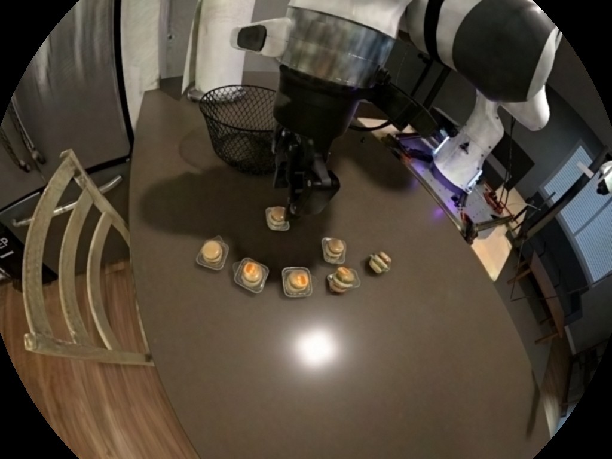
The point at (225,30) or the point at (286,152), farther from camera?
=> point at (225,30)
Is the packaged snack @ (277,223) more distant from the camera than 7 in?
=> Yes
From the wooden chair @ (56,191), how far is the black mesh basket @ (215,120) (inches)? Just the number.
=> 15.7
Depth estimate for the wooden chair @ (56,191), please. [inches] Just the number.
=> 9.7
